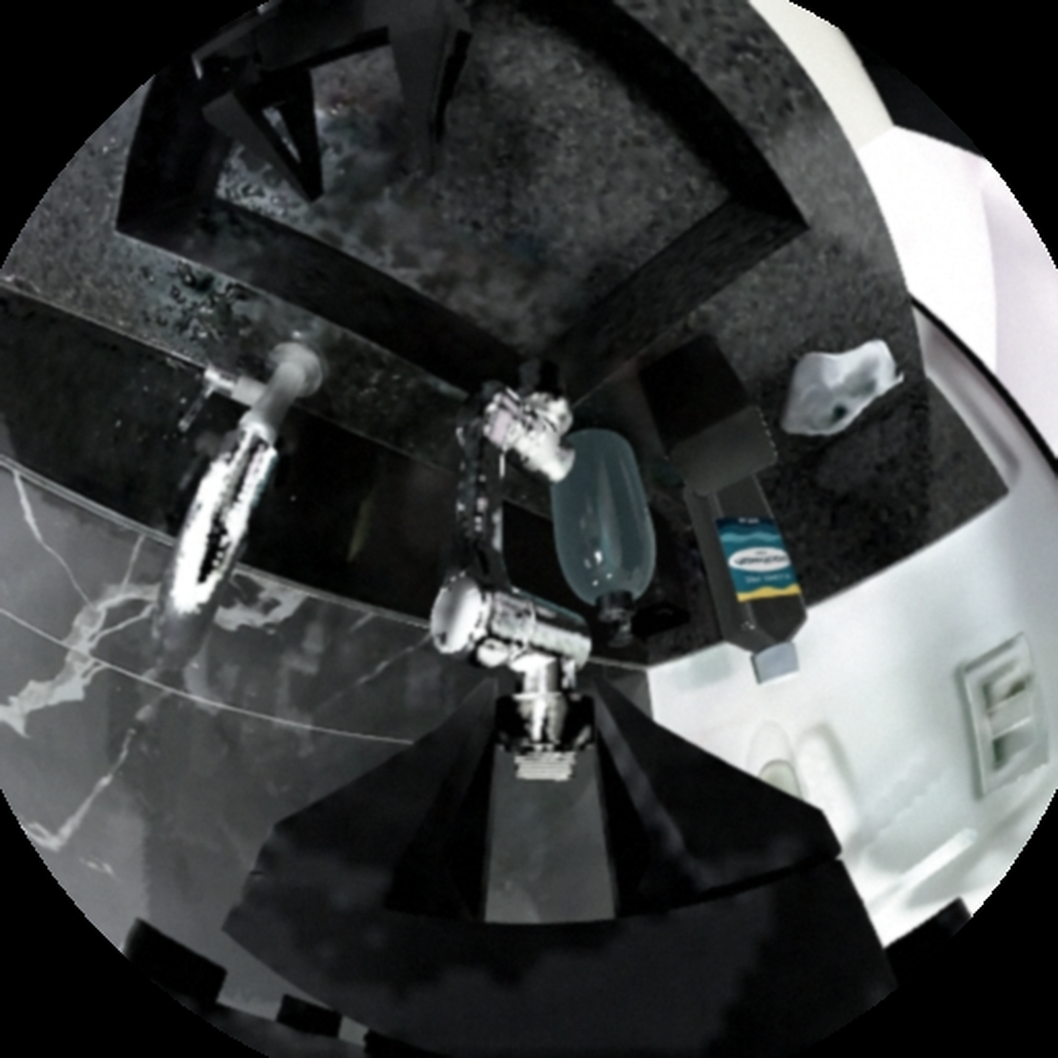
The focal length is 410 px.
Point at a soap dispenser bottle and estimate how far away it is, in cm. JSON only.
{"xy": [604, 513], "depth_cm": 28.1}
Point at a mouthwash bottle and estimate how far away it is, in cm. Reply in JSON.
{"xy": [730, 513], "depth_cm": 34.6}
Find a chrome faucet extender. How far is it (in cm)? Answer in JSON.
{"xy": [488, 637], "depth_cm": 8.3}
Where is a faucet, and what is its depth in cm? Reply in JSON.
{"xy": [298, 375], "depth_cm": 25.1}
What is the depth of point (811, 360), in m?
0.260
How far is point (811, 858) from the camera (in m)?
0.026
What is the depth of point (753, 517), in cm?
34.4
